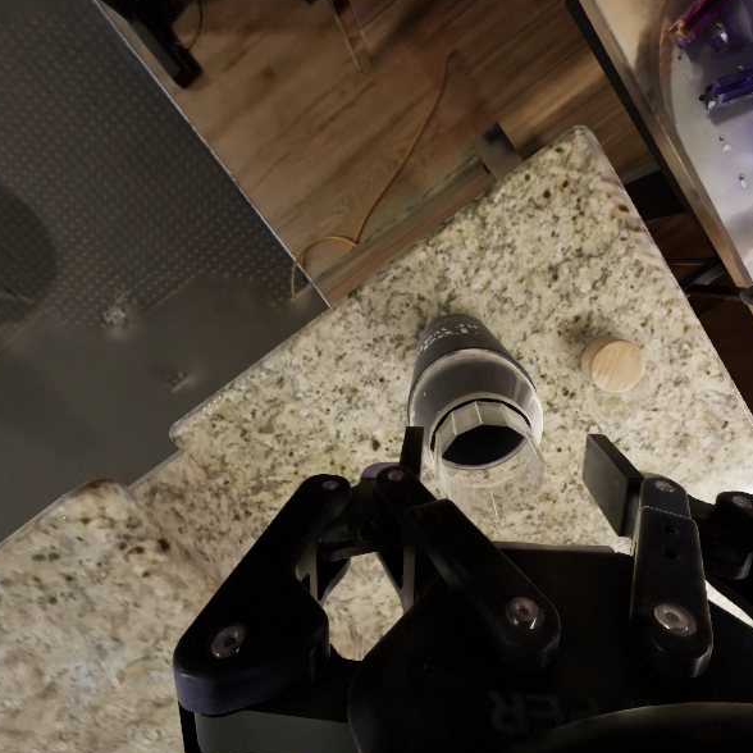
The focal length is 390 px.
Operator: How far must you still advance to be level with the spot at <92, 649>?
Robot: 8.7 cm
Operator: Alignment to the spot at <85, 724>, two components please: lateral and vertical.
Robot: Left by 31.7 cm, then down by 29.3 cm
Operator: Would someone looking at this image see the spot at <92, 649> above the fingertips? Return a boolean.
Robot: False
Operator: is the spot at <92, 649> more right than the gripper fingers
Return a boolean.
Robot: False
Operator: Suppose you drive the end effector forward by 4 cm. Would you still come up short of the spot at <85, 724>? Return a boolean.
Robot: True
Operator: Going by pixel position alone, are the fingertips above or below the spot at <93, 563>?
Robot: Above
